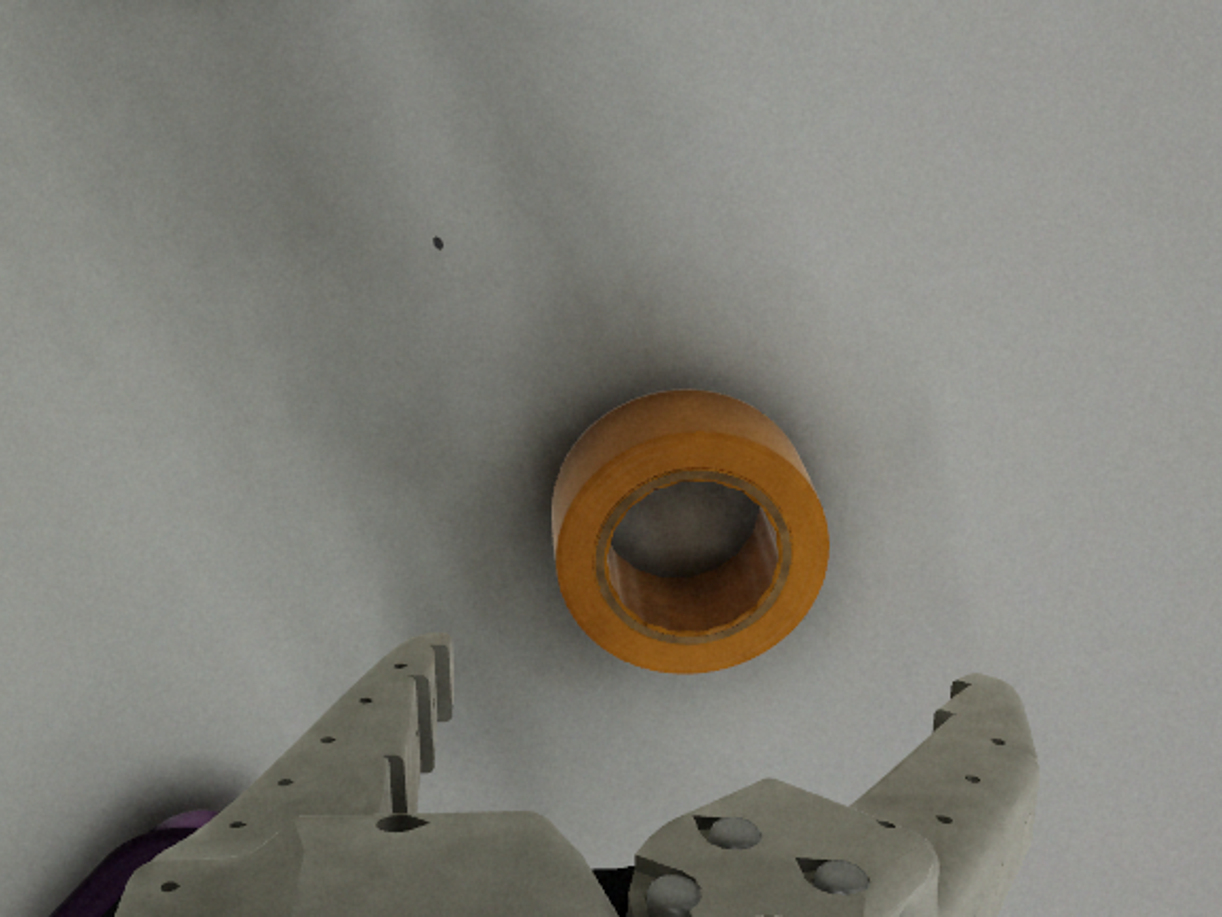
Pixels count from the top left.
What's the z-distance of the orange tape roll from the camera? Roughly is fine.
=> 9 inches.
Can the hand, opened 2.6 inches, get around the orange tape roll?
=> Yep.
